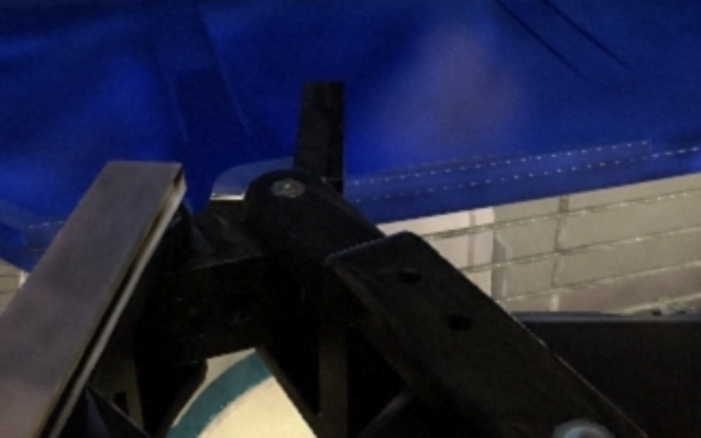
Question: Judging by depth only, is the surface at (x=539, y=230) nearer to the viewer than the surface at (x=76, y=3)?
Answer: No.

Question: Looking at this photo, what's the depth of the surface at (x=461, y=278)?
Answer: 9 cm.

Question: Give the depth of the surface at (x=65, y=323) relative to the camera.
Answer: 9 cm.

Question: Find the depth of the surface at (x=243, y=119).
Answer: 24 cm.

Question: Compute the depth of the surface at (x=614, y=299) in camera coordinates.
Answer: 144 cm.

